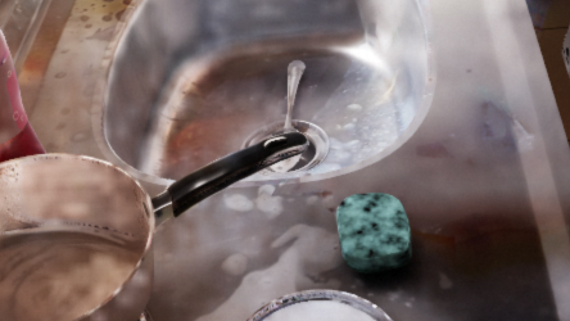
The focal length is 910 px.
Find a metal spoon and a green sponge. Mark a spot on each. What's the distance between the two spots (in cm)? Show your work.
Metal spoon: at (293, 81), depth ≈ 112.2 cm
Green sponge: at (367, 238), depth ≈ 69.4 cm
Gap across the image ≈ 16.3 cm
Depth gap = 112.2 − 69.4 = 42.8 cm
Distance = √(gap across the image² + depth gap²) = √(16.3² + 42.8²) = 45.8 cm
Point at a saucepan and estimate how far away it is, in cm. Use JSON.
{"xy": [35, 308], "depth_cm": 71.2}
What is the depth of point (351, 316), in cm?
65.8
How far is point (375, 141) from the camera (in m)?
1.025
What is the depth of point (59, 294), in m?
0.721
